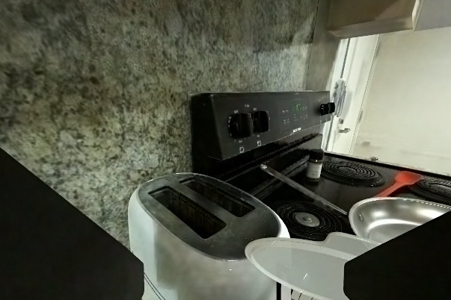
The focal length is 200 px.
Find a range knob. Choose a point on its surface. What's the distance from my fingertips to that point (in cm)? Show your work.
Where the fingertips would meet: at (243, 276), depth ≈ 7.4 cm
Range knob: at (265, 125), depth ≈ 46.2 cm
Forward = object depth − fingertip depth = 46.2 − 7.4 = 38.8 cm
Right of the fingertips ≈ 10.1 cm
Down from the fingertips ≈ -14.0 cm
Straight-line distance = √(forward² + right² + down²) = √(38.8² + 10.1² + (-14.0)²) = 42.5 cm
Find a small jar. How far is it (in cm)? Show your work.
Pixel: (310, 176)
Opposite edges: (312, 181), (315, 159)
Apparent span = √((315 − 312)² + (181 − 159)²) = 22 px
True span ≈ 7.5 cm
Depth = focal length × true span ÷ apparent span = 200 × 7.5 ÷ 22 = 68.2 cm
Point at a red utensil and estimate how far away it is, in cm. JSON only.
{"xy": [408, 178], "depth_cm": 65.2}
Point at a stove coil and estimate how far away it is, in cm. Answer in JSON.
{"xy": [312, 223], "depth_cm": 44.9}
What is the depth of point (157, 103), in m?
0.371
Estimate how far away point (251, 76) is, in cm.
55.8
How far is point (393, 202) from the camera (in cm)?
45.7
